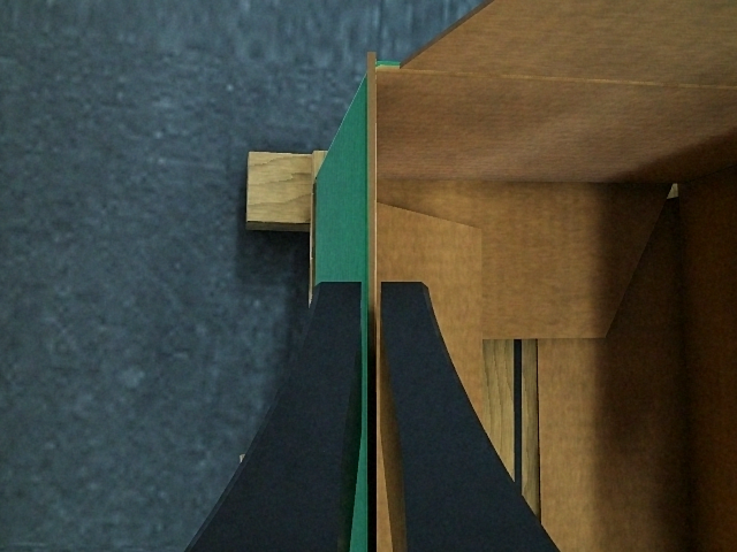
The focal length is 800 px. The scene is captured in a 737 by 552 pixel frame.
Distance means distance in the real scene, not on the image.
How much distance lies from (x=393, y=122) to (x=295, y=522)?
0.148m

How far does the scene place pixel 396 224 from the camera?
28.6 centimetres

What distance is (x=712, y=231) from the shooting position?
0.287 metres

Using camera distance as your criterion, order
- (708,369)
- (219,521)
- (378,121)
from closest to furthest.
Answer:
(219,521), (378,121), (708,369)

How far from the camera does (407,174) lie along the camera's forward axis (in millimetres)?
281

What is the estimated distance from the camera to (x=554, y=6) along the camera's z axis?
0.463 ft

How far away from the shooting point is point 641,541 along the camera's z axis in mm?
293

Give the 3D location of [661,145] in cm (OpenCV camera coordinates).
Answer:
(8.9, -4.0, 24.4)

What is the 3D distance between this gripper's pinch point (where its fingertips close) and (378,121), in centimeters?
10.0

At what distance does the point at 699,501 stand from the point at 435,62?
20.7 cm

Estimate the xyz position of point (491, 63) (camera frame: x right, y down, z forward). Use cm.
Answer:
(2.6, -4.5, 17.0)

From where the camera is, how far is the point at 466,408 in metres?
0.095

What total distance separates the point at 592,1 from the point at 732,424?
18.7 cm

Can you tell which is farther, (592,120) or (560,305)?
(560,305)

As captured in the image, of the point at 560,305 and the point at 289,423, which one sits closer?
the point at 289,423

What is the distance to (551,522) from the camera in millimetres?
289

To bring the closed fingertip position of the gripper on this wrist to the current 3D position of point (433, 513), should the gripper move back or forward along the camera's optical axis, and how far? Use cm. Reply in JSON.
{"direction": "back", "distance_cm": 4.2}

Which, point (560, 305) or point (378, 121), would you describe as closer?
point (378, 121)

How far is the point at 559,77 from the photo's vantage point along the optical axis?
0.180 metres

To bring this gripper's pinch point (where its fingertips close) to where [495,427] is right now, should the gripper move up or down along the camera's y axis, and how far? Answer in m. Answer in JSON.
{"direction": "down", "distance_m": 0.047}

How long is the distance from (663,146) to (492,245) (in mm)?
72

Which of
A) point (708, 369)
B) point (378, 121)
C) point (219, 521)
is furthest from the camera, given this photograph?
point (708, 369)

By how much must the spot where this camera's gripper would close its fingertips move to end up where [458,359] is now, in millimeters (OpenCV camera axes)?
(32, 22, 163)

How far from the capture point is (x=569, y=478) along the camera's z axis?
0.958 feet

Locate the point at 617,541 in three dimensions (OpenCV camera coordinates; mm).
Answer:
(91, 97, 292)

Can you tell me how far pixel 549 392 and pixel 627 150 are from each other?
95 millimetres

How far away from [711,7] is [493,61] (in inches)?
1.71
